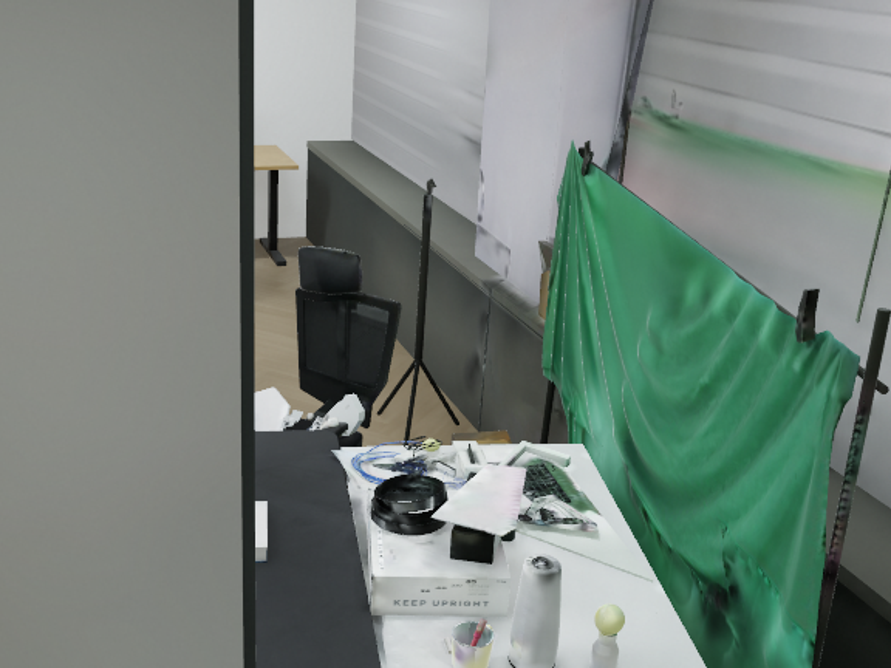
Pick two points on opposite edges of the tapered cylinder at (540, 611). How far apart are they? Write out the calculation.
Physical size ≈ 10.2 cm
Edges: (513, 609), (559, 613)
Size in pixels = √((559 - 513)² + (613 - 609)²) = 46 px
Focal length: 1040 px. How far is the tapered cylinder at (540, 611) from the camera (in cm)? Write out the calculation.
Distance from the camera = focal length × physical size / size in pixels = 1040 × 10.2 / 46 = 230.6 cm
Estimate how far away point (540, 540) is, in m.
2.863
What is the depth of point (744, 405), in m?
2.457
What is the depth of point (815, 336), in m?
2.145
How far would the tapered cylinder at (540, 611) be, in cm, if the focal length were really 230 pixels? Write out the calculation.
Distance from the camera = focal length × physical size / size in pixels = 230 × 10.2 / 46 = 51.0 cm
